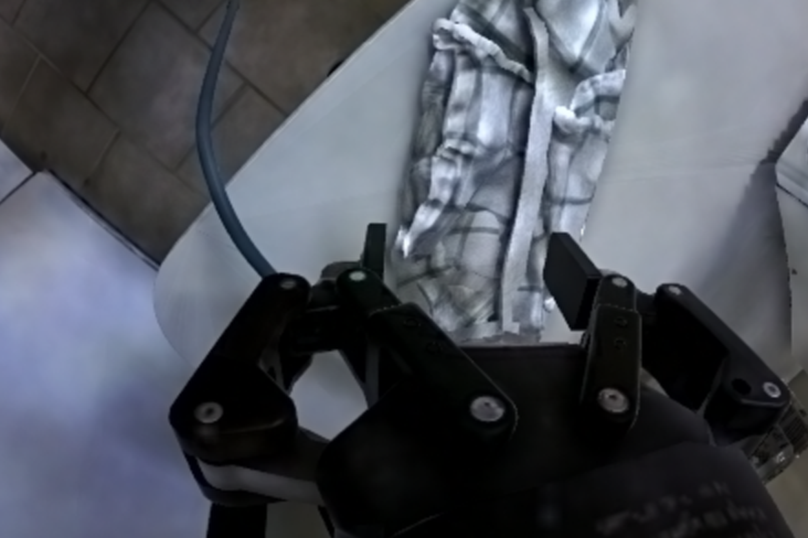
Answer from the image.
1. How far does the camera sit from the cable at <203, 132>?
8.6 inches.
2. How far does the camera sit from the white checked cloth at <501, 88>?
7.7 inches.
3. How far does the camera sit from the spot at <627, 213>?
9.7 inches.
